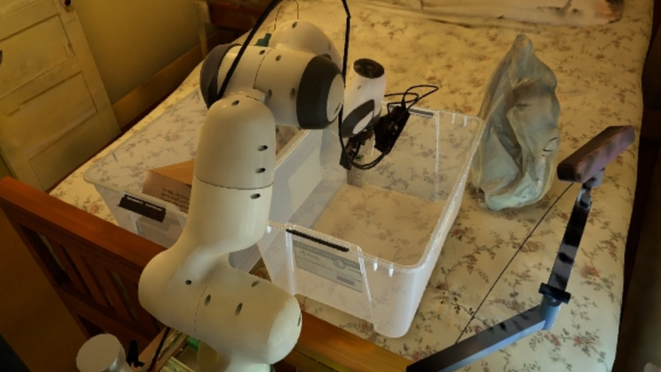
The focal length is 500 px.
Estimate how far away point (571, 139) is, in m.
1.508
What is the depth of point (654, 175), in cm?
234.5
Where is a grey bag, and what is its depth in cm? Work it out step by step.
Location: (516, 115)
Edge pixels: (509, 207), (529, 37)
Apparent size = √((529 - 509)² + (207 - 37)²) = 171 px
Physical size ≈ 41.8 cm
Distance from the camera = focal length × physical size / apparent size = 500 × 41.8 / 171 = 122.2 cm
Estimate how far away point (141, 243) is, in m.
1.171
